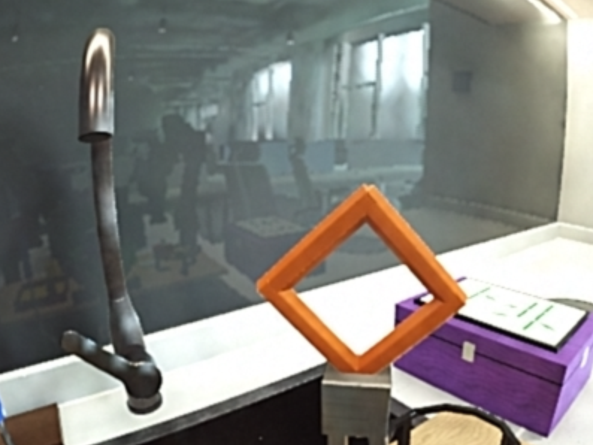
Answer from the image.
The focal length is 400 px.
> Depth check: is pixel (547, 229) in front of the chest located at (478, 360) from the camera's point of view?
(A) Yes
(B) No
B
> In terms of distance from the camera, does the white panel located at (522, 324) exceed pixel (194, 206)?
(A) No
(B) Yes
A
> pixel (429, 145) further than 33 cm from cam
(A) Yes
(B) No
A
